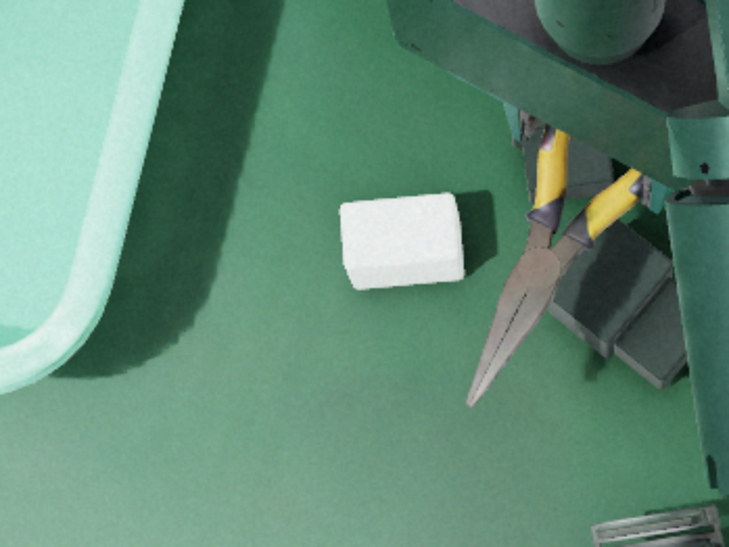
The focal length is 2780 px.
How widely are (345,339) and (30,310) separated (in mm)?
142

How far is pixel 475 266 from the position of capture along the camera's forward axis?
4.060 feet

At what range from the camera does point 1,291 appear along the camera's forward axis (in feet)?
4.105

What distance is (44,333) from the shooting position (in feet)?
3.750

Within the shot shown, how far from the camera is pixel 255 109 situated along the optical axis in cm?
126.2

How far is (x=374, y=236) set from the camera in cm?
119.8

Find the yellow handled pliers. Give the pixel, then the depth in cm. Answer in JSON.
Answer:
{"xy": [519, 303], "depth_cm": 110.0}

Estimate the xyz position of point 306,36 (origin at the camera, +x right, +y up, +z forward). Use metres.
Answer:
(-0.027, 0.108, 1.267)

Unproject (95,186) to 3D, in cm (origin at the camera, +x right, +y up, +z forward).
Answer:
(-11.2, 3.6, 115.4)

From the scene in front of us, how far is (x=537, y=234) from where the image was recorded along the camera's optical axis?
3.624 feet

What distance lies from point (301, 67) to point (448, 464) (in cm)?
19.4

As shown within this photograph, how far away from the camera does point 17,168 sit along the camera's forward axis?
126.3cm

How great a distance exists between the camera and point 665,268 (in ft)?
3.905
